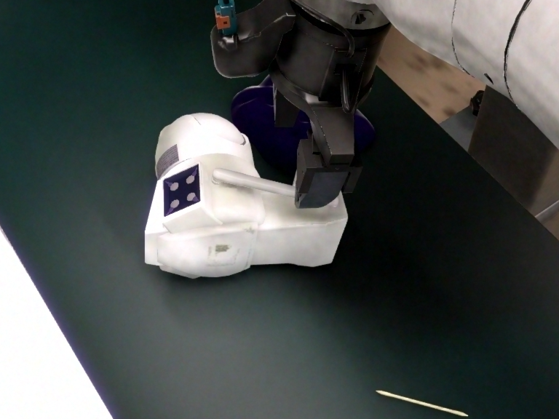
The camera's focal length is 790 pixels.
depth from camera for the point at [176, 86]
Roughly 0.857 m from the viewpoint.

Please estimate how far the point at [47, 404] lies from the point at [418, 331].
Close to 0.324 m.

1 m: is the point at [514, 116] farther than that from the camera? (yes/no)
no

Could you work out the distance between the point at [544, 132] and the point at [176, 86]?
I'd say 0.621 m.

